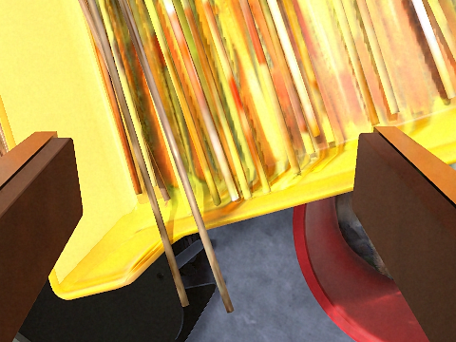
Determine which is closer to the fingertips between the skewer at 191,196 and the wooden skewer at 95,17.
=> The skewer.
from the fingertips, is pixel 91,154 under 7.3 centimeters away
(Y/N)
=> N.
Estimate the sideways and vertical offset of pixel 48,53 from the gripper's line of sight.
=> 7.0 centimeters to the left, then 0.3 centimeters up.
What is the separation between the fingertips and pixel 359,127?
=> 11.4 centimeters.
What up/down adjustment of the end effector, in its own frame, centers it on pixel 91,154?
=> 3.8 centimeters down.
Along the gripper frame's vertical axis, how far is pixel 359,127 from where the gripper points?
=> 2.2 centimeters down.
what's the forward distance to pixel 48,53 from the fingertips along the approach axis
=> 12.6 centimeters.
